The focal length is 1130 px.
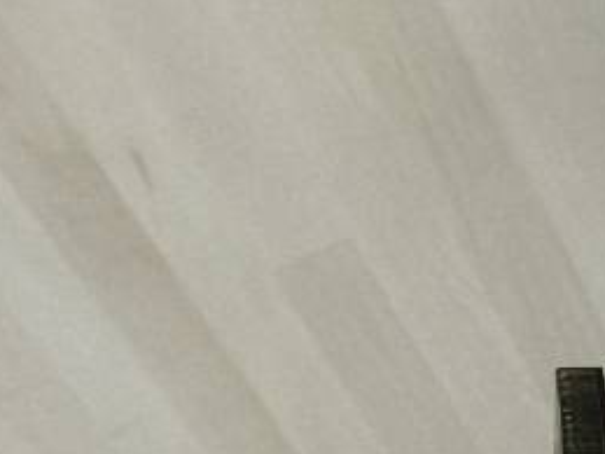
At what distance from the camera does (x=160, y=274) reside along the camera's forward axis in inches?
21.06

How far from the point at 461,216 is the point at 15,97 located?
7.70 inches

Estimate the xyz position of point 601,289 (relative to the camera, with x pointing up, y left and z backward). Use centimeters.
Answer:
(-2.7, -13.2, -48.5)

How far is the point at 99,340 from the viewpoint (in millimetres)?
559

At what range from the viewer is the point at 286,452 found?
1.853 feet

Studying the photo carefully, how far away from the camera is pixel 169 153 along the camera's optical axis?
50.6cm

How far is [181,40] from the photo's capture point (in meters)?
0.48

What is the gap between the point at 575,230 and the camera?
0.48 meters

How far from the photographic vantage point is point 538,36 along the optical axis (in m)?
0.44

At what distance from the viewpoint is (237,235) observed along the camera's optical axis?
0.52 meters

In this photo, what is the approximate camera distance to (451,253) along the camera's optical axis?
495 millimetres

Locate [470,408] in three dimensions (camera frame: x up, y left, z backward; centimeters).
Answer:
(-8.6, -7.9, -52.8)

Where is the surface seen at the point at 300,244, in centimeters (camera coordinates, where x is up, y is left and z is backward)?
(-0.8, 0.0, -51.1)
